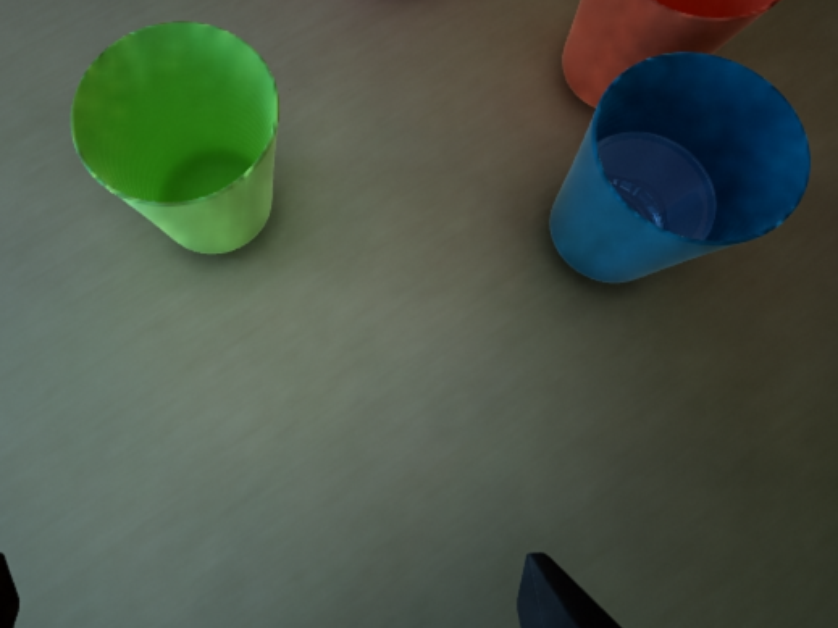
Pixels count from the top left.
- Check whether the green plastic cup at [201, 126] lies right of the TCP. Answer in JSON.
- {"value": false}
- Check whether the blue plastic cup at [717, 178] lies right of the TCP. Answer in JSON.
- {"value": true}
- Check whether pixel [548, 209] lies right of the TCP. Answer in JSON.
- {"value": true}
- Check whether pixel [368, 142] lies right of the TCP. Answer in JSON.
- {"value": true}
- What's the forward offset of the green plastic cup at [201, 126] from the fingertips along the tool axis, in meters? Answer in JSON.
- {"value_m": 0.225}
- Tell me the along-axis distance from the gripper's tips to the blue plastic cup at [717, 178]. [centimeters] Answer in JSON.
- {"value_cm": 18.4}
